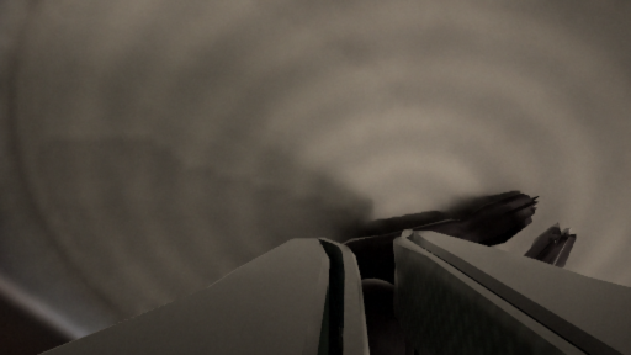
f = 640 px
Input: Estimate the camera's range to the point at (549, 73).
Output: 7.2cm
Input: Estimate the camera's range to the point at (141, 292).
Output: 10.3cm
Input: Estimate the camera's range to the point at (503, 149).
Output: 8.0cm
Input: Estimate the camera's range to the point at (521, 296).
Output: 3.9cm
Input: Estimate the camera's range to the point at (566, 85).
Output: 7.3cm
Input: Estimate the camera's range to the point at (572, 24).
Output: 6.8cm
